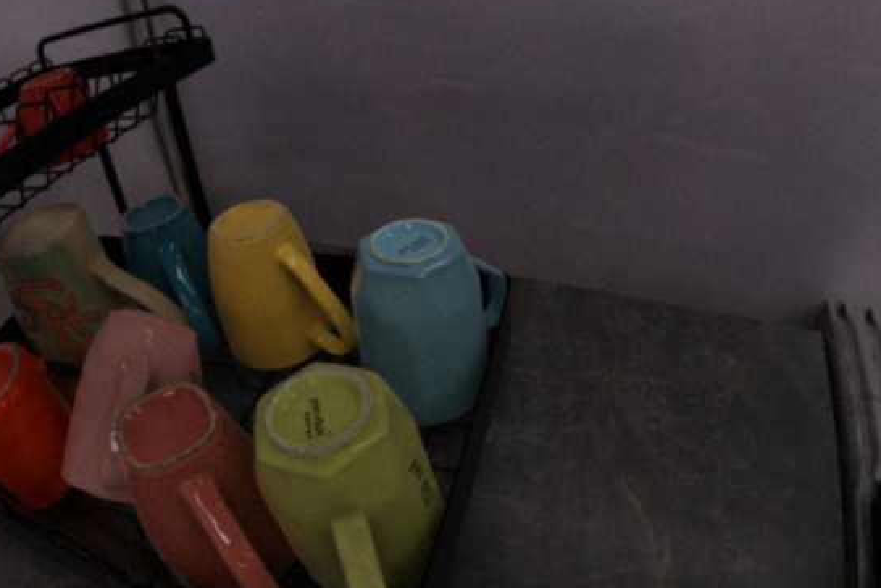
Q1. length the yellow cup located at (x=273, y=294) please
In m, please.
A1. Around 0.120 m long.

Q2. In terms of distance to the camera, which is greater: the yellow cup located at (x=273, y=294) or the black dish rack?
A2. the yellow cup

